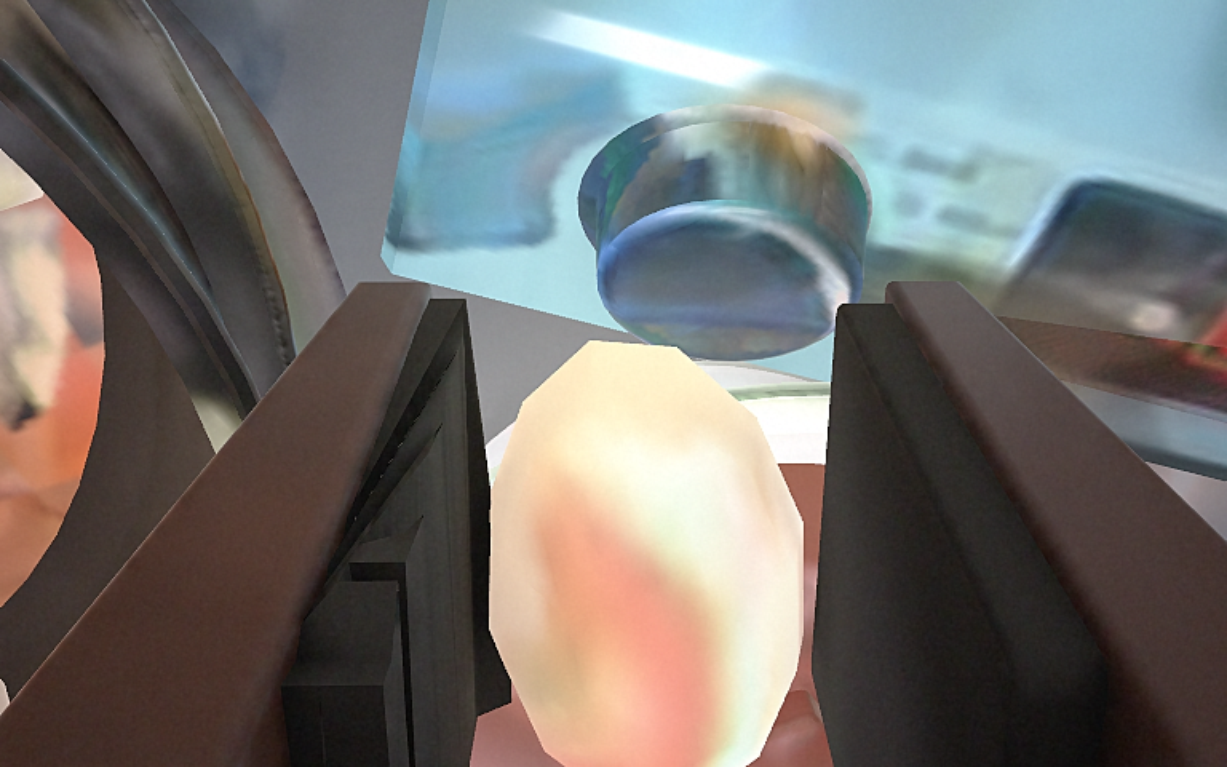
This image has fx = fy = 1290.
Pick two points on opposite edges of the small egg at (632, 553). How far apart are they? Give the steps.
True size ≈ 1.9 cm
Edge pixels: (490, 553), (803, 553)
Apparent size = 803 - 490 = 313 px
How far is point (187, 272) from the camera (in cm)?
11.7
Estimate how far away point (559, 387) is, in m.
0.076
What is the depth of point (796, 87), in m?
0.181
